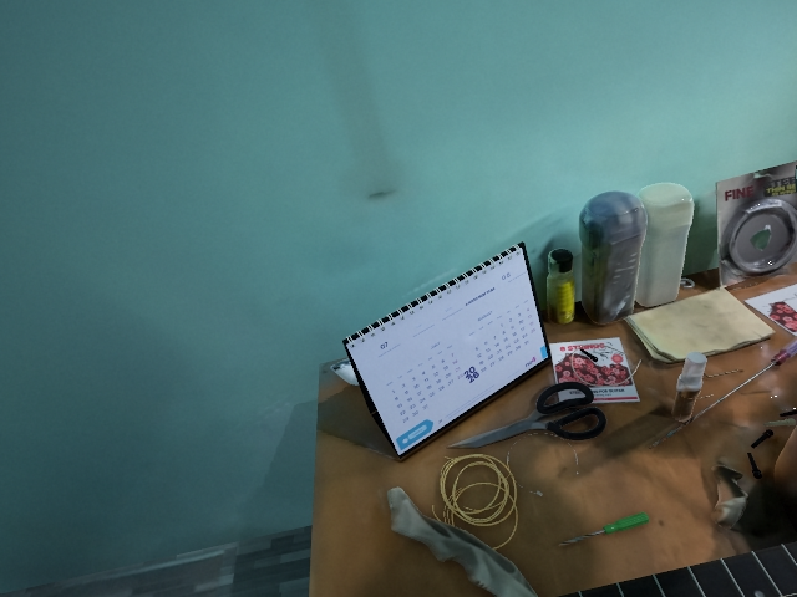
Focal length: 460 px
The physical width of the desk calendar comes out to 10.0 inches.
The string package located at <617, 377> sits 23.2 inches from the camera.
